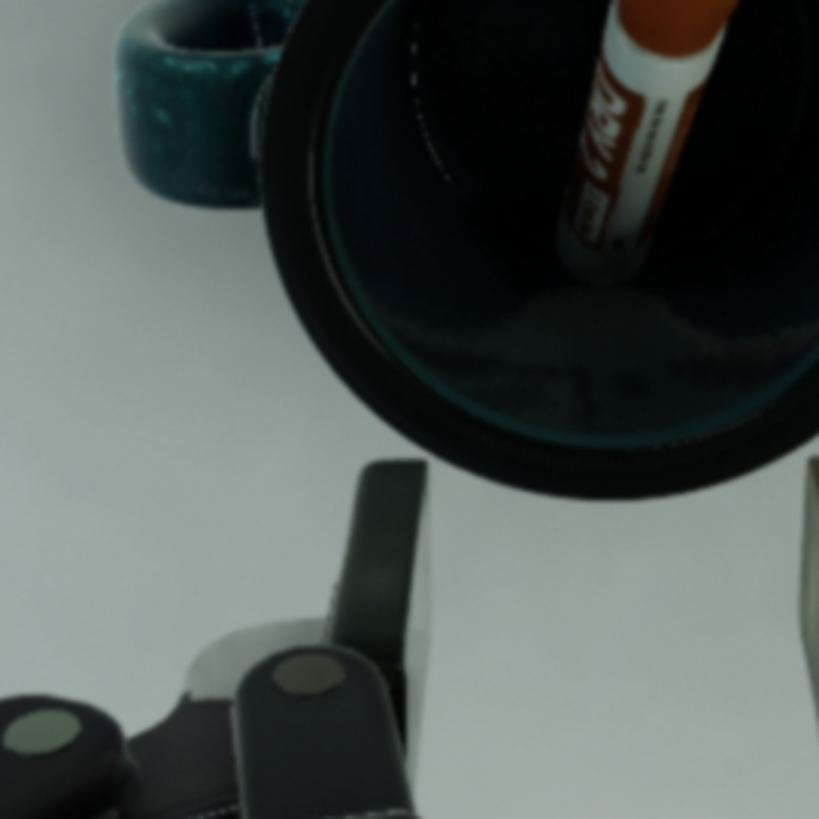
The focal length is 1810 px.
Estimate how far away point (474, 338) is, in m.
0.303
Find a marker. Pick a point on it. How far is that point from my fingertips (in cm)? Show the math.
Where the fingertips would meet: at (619, 539), depth ~ 19.1 cm
Marker: at (629, 174), depth ~ 29.6 cm
Ahead = object depth - fingertip depth = 29.6 - 19.1 = 10.5 cm
Right of the fingertips ~ 0.4 cm
Down from the fingertips ~ -4.0 cm
Straight-line distance = sqrt(ahead**2 + right**2 + down**2) = sqrt(10.5**2 + 0.4**2 + (-4.0)**2) = 11.2 cm
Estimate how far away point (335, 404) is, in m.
0.380
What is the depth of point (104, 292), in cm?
37.3
